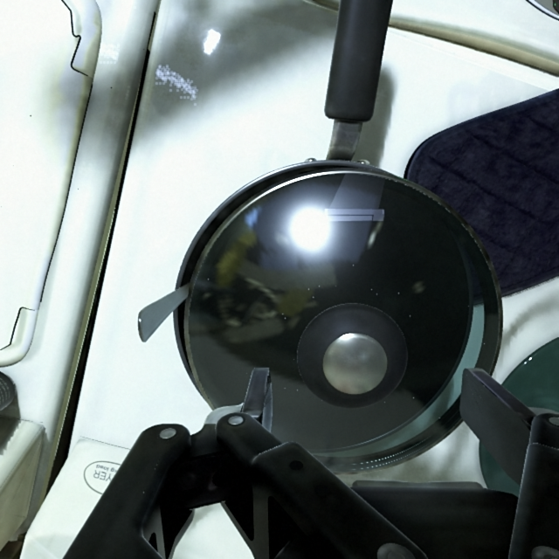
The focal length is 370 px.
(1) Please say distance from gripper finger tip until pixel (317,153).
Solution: About 217 millimeters.
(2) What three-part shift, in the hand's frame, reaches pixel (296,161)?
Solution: 26 millimeters to the left, then 114 millimeters up, then 180 millimeters forward.
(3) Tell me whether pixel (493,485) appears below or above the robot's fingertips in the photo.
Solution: Below.
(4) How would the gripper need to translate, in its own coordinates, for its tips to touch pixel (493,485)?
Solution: 180 millimeters to the right, then 206 millimeters down, then 192 millimeters forward.
